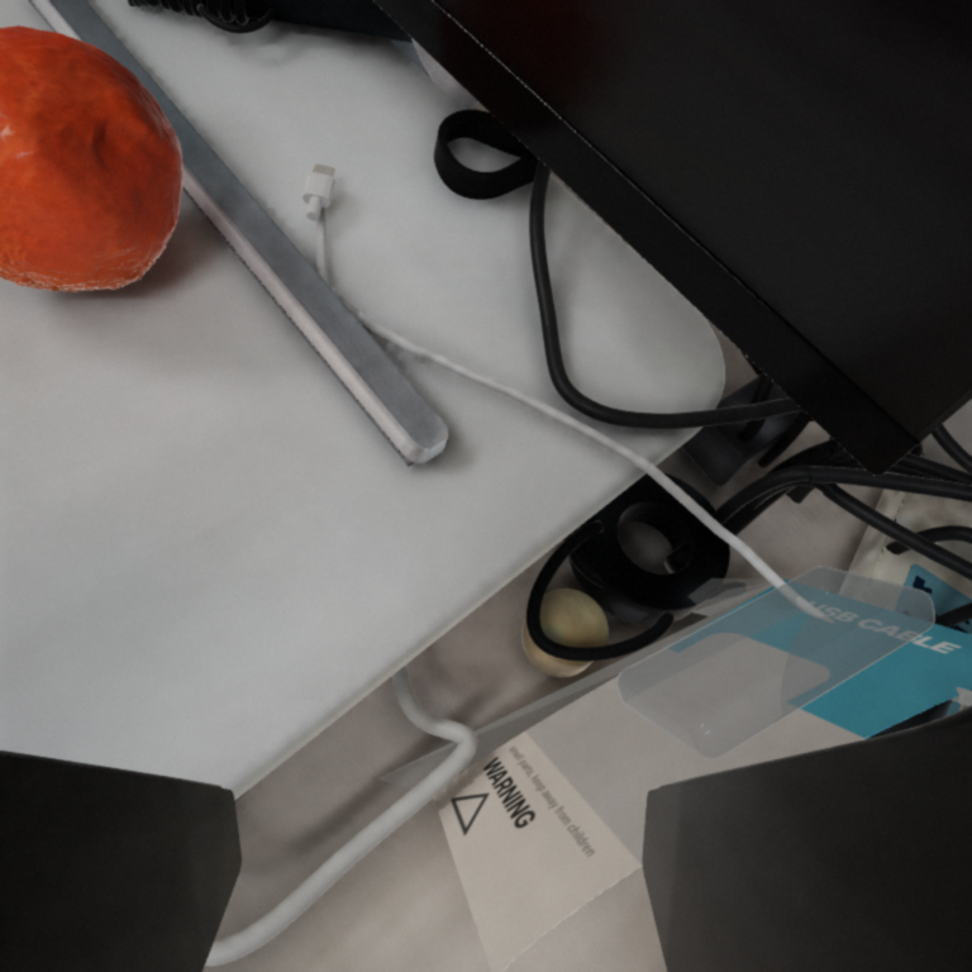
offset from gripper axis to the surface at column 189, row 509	0.085 m left / 0.014 m down
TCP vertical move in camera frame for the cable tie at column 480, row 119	Up
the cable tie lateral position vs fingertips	0.003 m right
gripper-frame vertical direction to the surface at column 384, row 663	Down
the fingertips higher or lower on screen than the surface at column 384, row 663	Lower
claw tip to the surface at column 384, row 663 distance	0.137 m
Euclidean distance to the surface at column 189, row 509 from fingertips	0.171 m
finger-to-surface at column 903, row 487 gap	0.248 m
